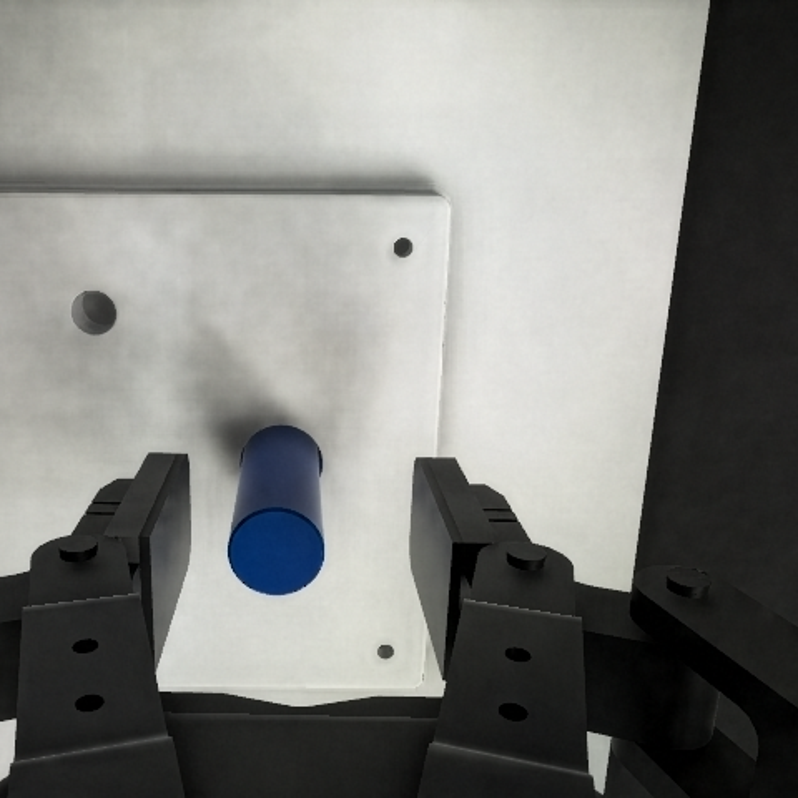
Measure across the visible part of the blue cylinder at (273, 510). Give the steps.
Physical size ≈ 1.5 cm
Opposite edges: (234, 510), (322, 510)
Size in pixels = 322 - 234 = 88 px
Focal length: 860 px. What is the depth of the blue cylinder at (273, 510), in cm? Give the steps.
Distance from the camera = focal length * physical size / size in pixels = 860 * 1.5 / 88 = 14.7 cm
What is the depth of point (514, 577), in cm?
10.7
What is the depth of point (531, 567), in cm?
10.8
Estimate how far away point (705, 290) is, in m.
0.184
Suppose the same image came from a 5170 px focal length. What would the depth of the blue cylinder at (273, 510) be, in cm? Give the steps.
Distance from the camera = focal length * physical size / size in pixels = 5170 * 1.5 / 88 = 88.1 cm
